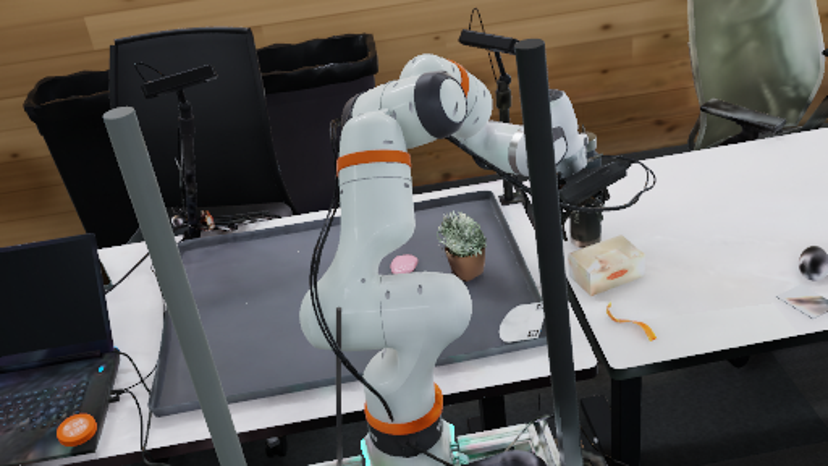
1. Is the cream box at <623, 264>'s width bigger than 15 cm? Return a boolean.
false
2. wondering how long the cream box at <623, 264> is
16 cm
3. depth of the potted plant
193 cm
